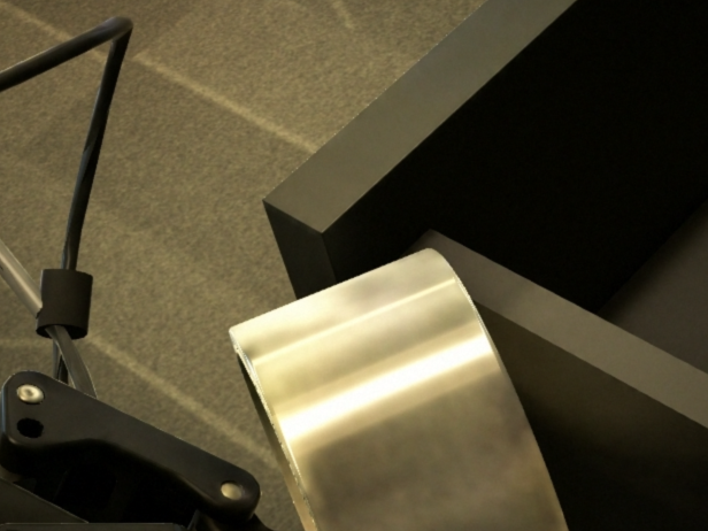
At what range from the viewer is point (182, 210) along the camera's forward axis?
1.61 meters

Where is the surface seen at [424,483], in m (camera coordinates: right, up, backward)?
(0.014, -0.044, -0.361)

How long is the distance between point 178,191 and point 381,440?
50.37 inches

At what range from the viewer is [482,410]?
36.3 centimetres

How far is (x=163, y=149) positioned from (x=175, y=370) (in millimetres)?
272

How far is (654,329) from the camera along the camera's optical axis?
509 millimetres

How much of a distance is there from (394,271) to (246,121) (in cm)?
129.4

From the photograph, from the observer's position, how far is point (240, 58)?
173.6cm

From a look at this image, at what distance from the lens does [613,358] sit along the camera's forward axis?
0.40 metres

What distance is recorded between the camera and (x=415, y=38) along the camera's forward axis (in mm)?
1703

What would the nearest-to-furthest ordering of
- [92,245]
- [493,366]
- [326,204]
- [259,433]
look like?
[493,366], [326,204], [259,433], [92,245]

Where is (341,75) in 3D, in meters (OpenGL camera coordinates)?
(-0.011, 0.181, -1.689)

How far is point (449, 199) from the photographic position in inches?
17.27

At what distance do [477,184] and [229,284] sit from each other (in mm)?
1100

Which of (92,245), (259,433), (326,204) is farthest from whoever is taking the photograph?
(92,245)

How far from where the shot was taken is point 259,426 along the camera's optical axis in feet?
4.67

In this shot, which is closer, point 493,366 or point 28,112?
point 493,366

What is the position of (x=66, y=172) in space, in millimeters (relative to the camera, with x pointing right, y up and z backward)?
(-271, 87, -1674)

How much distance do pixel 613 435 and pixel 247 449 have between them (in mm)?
1012

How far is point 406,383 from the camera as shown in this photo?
0.37 meters

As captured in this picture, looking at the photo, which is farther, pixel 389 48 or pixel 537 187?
pixel 389 48

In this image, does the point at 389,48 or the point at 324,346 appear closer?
the point at 324,346

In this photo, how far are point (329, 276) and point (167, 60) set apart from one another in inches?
53.67
